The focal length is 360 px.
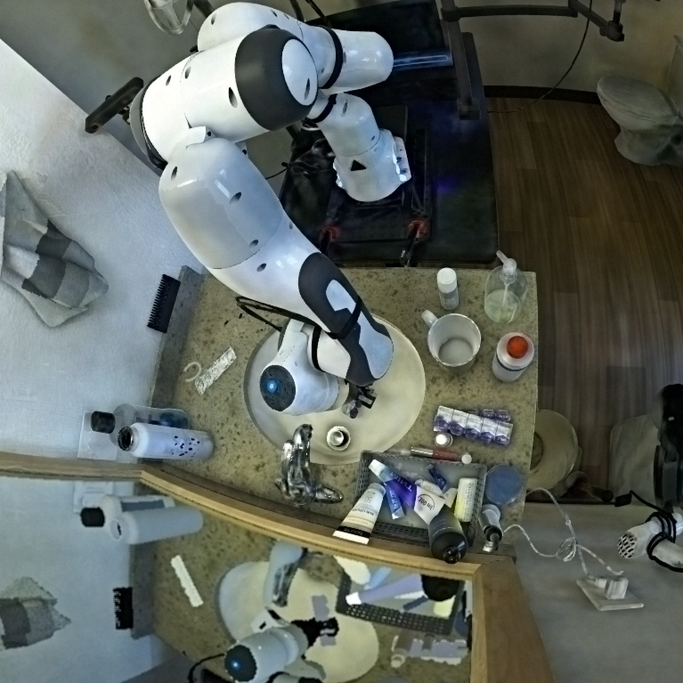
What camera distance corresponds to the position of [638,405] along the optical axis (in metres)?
1.147

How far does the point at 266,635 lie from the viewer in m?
0.233

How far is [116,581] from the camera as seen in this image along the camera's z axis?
0.244 m

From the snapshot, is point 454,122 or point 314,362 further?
point 454,122

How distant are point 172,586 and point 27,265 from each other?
0.568 meters

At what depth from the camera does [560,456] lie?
3.424ft

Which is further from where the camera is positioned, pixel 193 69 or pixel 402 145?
pixel 402 145

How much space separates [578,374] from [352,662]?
4.867 feet

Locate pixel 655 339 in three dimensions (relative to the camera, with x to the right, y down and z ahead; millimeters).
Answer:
(1439, -9, 1179)

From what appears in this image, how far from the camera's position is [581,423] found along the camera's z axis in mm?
1228

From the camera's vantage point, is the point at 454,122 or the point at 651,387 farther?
the point at 651,387

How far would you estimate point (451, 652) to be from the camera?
225 mm

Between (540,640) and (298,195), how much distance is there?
1.036m

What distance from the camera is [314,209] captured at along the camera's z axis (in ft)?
2.923

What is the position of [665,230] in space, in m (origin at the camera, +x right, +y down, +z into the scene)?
(1.716, -0.590, 1.259)

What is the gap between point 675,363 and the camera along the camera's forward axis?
111.3cm

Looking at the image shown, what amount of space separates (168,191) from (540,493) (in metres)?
1.551

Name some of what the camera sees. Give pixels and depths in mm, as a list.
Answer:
- tall white bottle [162,439]: 646 mm
- white hair dryer [659,536]: 385 mm
- white mug [461,350]: 665 mm
- sun cream tube [359,527]: 541 mm
- towel [32,268]: 455 mm
